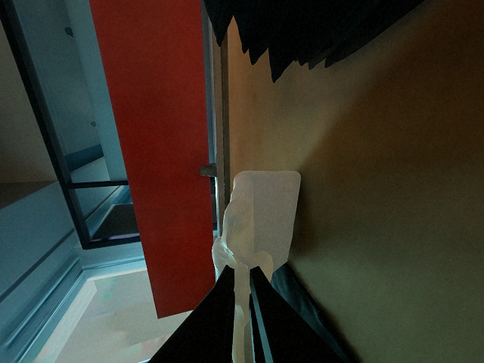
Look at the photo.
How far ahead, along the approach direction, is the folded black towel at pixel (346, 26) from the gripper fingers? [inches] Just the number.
1.7
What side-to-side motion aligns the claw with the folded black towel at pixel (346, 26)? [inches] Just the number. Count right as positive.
+2.6
